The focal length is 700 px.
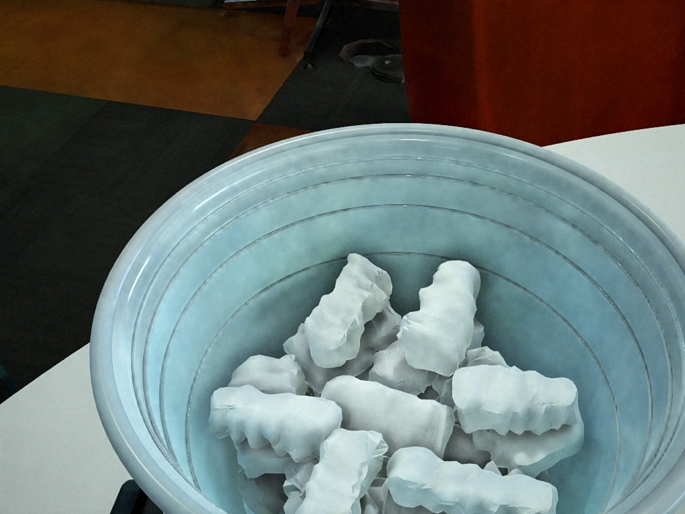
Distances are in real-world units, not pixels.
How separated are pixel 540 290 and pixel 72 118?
73.67 inches

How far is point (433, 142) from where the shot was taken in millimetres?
143

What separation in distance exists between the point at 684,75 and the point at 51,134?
147.4cm

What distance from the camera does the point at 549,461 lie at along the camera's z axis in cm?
13.1

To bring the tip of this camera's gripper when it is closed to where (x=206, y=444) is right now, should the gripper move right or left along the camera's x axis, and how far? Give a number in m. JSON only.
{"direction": "left", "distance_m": 0.034}

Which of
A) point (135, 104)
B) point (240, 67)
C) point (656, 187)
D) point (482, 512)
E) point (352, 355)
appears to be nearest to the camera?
point (482, 512)

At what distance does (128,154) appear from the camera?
168.7 cm

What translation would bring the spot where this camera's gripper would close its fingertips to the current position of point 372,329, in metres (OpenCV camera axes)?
(0.000, -0.031, 0.002)

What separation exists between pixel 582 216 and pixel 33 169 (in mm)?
1721

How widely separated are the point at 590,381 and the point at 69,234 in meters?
1.477

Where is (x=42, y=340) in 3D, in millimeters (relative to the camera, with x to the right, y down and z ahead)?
(-541, 151, 1254)

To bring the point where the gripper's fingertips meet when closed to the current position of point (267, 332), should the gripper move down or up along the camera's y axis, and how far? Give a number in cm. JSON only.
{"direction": "up", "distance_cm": 2.9}

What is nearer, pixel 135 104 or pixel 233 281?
pixel 233 281

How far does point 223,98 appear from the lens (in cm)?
186.8

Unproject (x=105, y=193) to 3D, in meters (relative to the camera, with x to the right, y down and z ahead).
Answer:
(-0.536, -0.143, 1.573)

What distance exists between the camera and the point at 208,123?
69.99 inches

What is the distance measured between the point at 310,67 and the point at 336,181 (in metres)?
1.894

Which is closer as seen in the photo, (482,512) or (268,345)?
(482,512)

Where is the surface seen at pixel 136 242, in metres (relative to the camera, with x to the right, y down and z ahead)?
(-0.035, -0.002, 0.120)

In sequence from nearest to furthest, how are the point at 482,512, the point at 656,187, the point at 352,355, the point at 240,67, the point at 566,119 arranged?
the point at 482,512, the point at 352,355, the point at 656,187, the point at 566,119, the point at 240,67

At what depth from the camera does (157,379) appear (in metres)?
0.118

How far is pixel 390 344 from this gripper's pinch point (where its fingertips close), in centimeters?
2.8

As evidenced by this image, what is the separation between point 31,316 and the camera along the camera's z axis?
129.9 centimetres

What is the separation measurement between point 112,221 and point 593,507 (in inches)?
58.46

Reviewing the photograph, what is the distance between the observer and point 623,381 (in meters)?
0.125

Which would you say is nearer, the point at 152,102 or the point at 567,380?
the point at 567,380

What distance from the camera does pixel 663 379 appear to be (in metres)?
0.109
